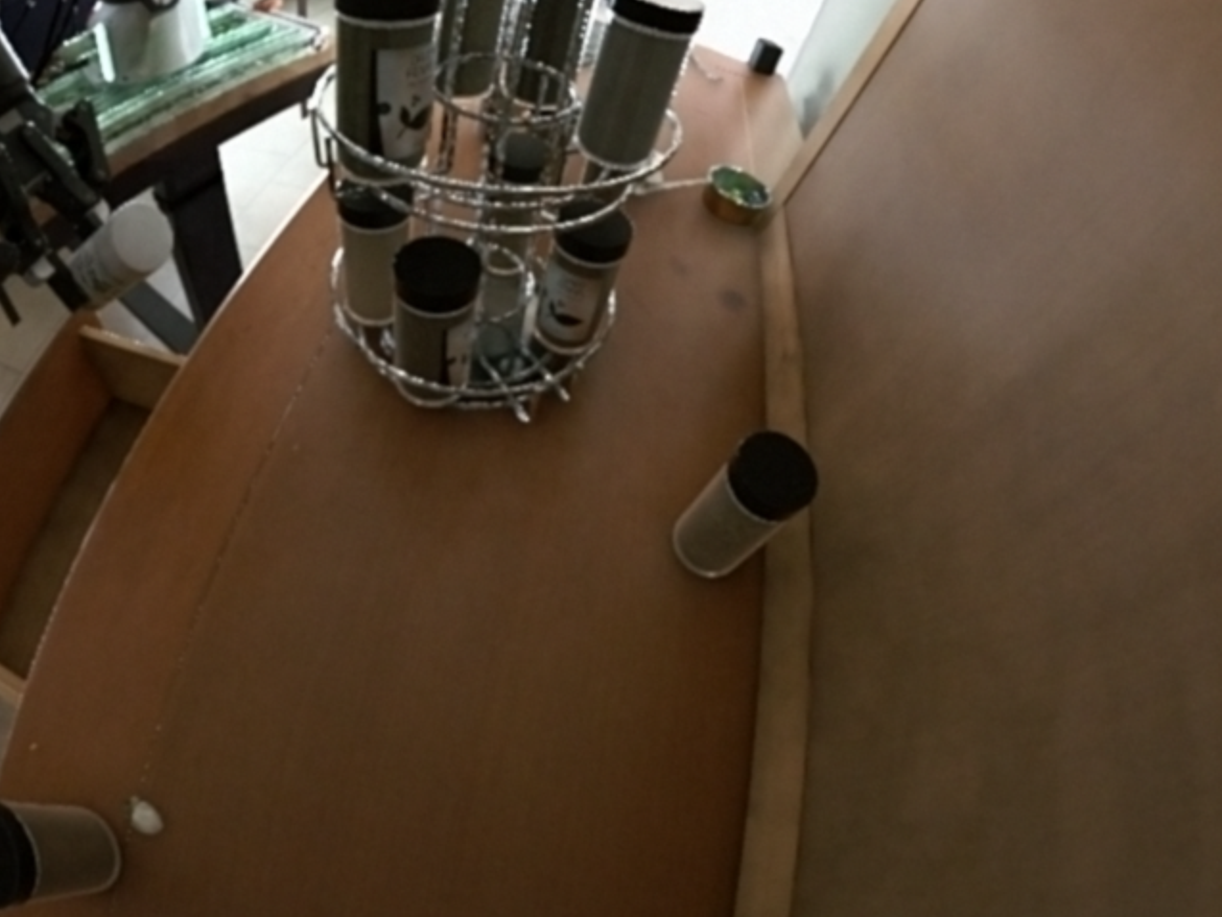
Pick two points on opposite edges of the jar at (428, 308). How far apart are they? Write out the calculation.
Actual size: about 4.1 cm
Edge pixels: (393, 303), (475, 315)
Size in the image = sqrt((475 - 393)^2 + (315 - 303)^2) = 83 px
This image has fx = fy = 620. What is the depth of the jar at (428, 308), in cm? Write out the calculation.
Depth = focal length * actual size / size in the image = 620 * 4.1 / 83 = 30.6 cm
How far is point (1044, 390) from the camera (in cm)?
18.8
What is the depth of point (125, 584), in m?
0.243
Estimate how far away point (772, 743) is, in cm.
26.3
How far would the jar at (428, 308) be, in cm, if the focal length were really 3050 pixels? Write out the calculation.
Depth = focal length * actual size / size in the image = 3050 * 4.1 / 83 = 150.7 cm
